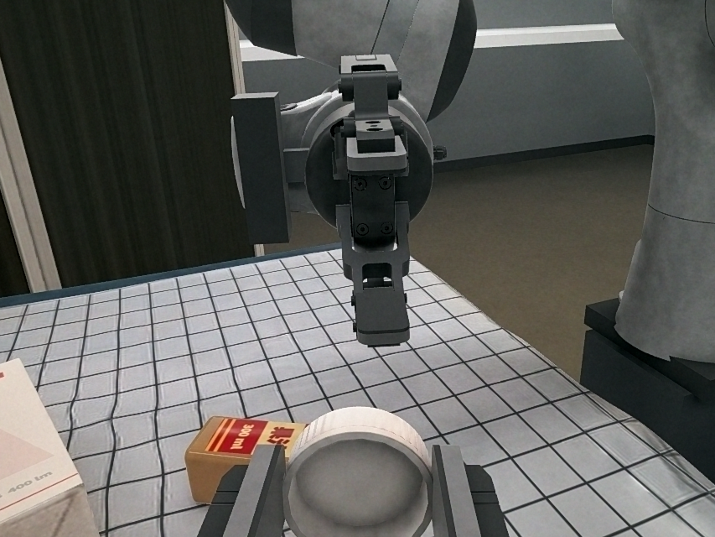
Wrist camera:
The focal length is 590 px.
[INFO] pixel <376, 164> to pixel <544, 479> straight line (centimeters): 34.6
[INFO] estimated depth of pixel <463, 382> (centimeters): 58.2
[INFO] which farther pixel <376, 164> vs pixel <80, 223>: pixel <80, 223>
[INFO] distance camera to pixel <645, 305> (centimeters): 58.5
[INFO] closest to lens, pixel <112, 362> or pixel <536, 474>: pixel <536, 474>
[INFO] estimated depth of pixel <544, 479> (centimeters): 45.6
